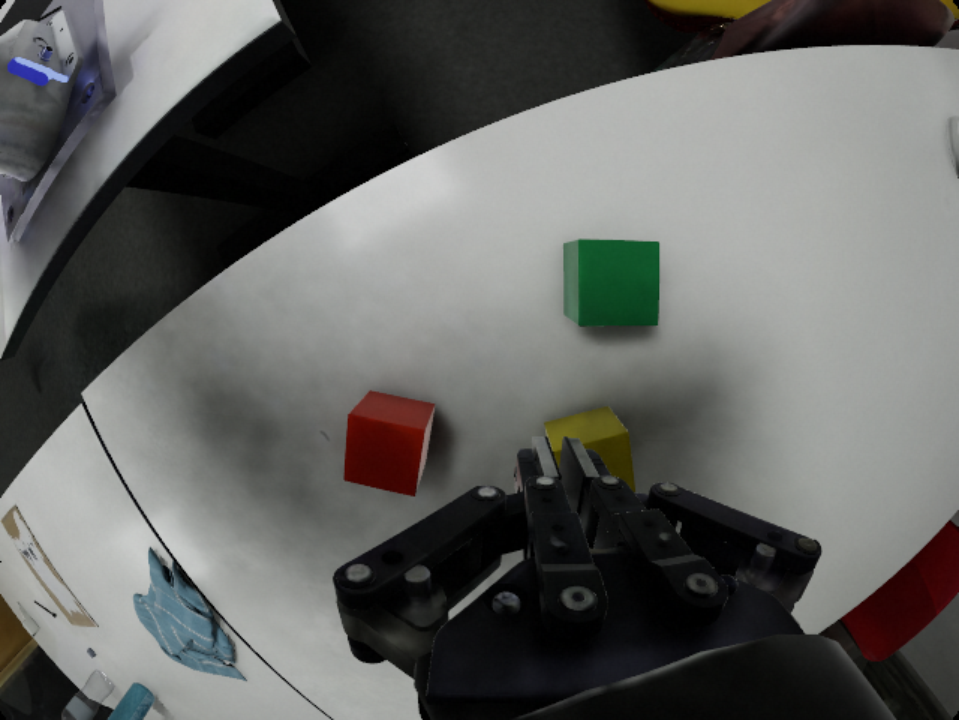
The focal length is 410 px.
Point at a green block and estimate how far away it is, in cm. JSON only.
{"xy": [600, 291], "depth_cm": 22.1}
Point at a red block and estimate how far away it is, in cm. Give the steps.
Position in the image: (406, 426)
Edge pixels: (346, 434), (426, 450)
Span in the image = sqrt((426 - 346)**2 + (450 - 434)**2) = 82 px
Actual span ~ 5.2 cm
Distance = focal length * actual span / span in the image = 410 * 5.2 / 82 = 26.0 cm
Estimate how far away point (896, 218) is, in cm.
23.7
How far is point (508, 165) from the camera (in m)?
0.251
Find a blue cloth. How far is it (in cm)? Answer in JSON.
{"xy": [186, 608], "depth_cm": 34.4}
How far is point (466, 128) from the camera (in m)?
0.902
